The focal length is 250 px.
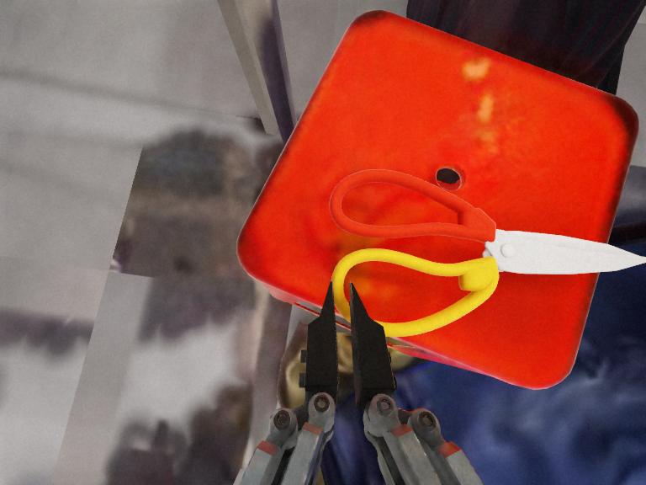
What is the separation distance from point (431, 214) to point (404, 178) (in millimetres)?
59

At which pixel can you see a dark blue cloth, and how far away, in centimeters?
(361, 468), 45.0 centimeters

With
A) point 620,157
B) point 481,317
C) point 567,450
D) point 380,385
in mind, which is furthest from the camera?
point 567,450

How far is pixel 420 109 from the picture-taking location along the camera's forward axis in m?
0.21

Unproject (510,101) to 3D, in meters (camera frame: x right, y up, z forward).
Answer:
(0.160, 0.120, 0.215)

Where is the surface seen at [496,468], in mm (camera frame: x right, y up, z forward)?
(305, -396, 443)

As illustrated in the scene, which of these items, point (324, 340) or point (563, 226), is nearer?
point (324, 340)

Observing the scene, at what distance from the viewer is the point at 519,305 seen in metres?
0.19

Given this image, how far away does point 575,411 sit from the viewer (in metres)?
0.45

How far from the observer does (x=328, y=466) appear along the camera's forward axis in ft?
1.67

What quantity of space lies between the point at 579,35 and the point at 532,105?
58 millimetres

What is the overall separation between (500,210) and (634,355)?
0.51m

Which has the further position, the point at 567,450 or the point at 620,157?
the point at 567,450

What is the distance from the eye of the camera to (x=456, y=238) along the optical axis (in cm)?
19.6

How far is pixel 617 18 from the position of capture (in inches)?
7.92

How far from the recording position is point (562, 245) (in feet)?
0.50

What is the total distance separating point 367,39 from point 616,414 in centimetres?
72.3

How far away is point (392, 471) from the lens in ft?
0.28
